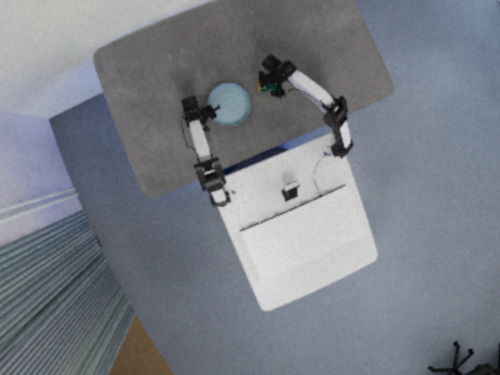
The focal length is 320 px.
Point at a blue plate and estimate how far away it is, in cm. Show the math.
Position in the image: (232, 101)
Opposite edges: (219, 85), (238, 123)
Size in the image = sqrt((238 - 219)**2 + (123 - 85)**2) = 42 px
Real size ~ 19.4 cm
Depth = focal length * real size / size in the image = 320 * 19.4 / 42 = 147.8 cm
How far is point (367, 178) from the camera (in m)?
2.283
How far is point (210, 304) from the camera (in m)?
2.205
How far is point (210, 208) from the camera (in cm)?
221.5
